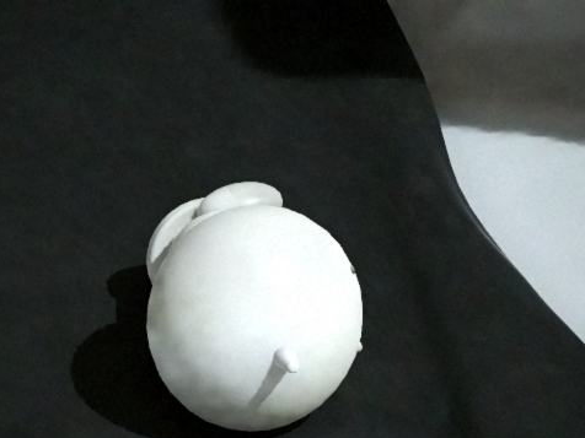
width of the small white round figurine at pixel column 235, row 302 in scene: 0.046 metres
depth of the small white round figurine at pixel column 235, row 302: 0.561 metres
